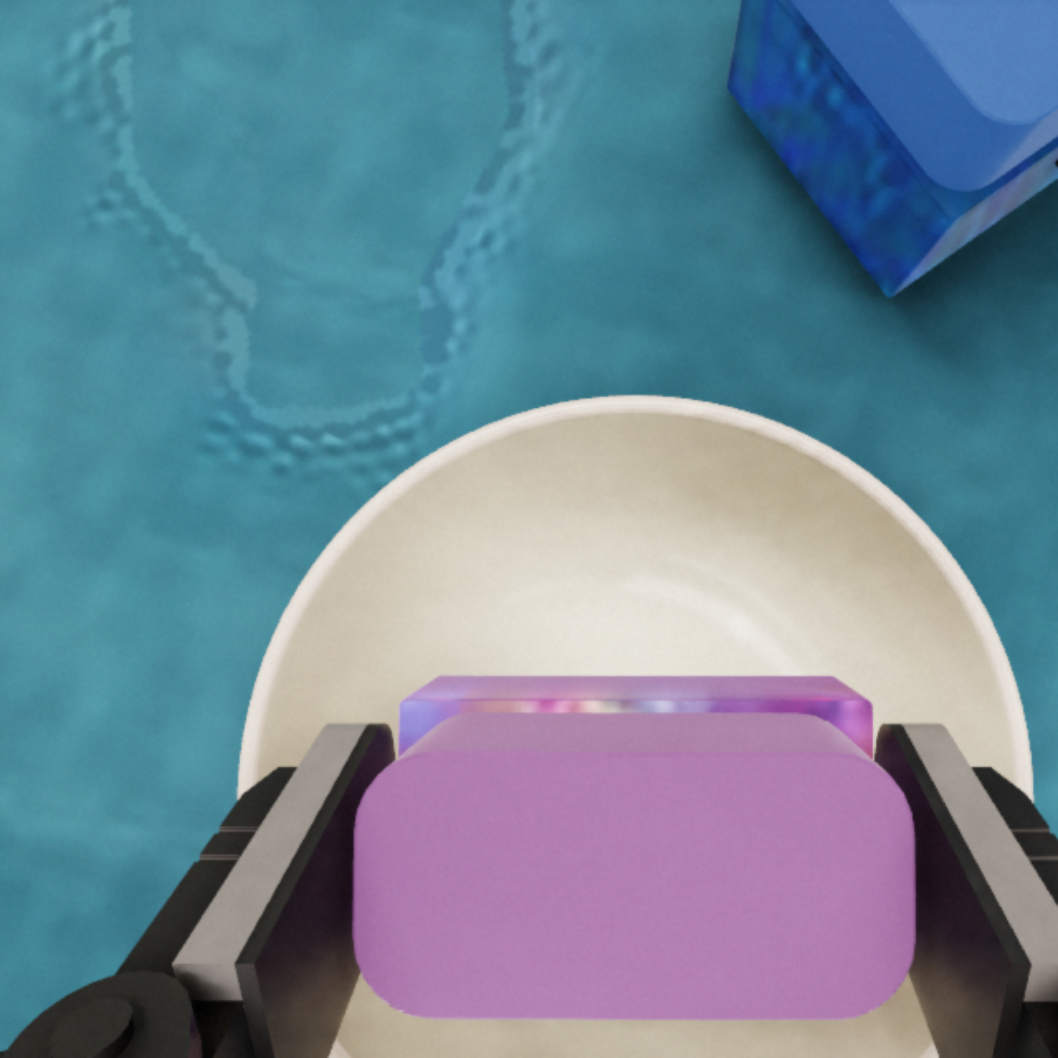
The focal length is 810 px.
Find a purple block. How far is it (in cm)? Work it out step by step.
Pixel: (579, 810)
Edge pixels: (354, 848), (914, 848)
Size in pixels = 914 - 354 = 560 px
Real size: about 5.8 cm
Depth = focal length * real size / size in pixels = 810 * 5.8 / 560 = 8.4 cm
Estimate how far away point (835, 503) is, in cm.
13.4
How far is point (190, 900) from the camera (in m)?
0.076
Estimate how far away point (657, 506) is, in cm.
15.5
